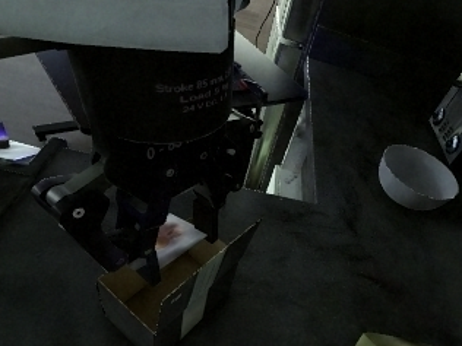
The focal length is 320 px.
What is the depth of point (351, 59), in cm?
110.1
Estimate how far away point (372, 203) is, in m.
0.673
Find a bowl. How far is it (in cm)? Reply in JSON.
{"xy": [424, 184], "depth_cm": 75.1}
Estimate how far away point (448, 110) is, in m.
0.914
